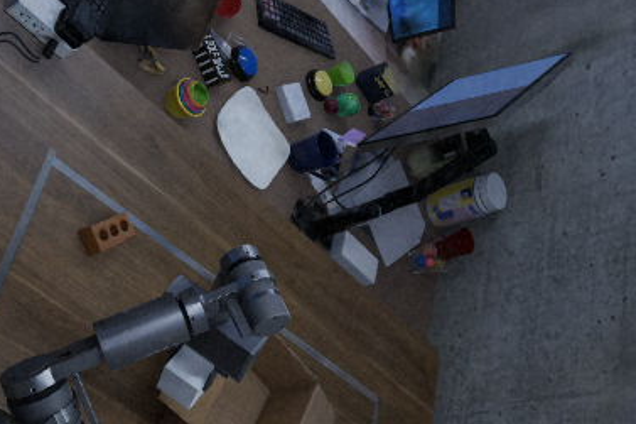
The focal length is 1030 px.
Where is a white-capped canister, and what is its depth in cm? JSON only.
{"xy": [464, 196], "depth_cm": 291.2}
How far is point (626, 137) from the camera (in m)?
2.795
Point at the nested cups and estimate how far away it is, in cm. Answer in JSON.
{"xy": [177, 100], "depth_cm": 219.2}
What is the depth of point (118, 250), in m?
1.956
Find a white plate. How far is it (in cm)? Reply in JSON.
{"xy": [243, 117], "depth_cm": 242.1}
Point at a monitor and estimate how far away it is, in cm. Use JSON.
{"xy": [505, 90], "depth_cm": 262.1}
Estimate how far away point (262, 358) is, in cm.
212.2
